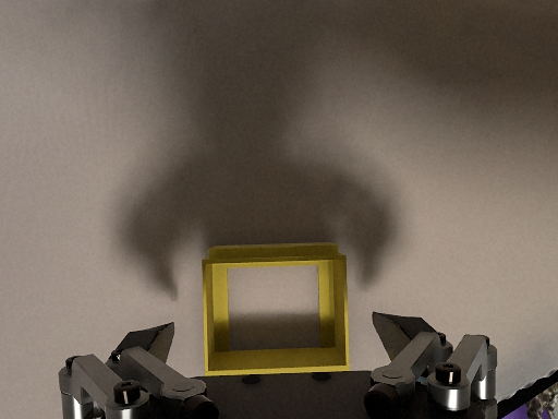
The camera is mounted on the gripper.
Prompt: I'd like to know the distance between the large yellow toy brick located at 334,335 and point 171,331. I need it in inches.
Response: Best guess: 3 inches.

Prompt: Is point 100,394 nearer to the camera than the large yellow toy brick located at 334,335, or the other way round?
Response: It's point 100,394.

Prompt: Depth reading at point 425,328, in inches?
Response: It's roughly 7 inches from the lens.

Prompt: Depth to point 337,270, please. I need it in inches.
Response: It's about 9 inches away.

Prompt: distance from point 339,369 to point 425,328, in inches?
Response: Around 2 inches, point to point.

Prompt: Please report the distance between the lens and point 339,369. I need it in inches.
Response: Around 8 inches.

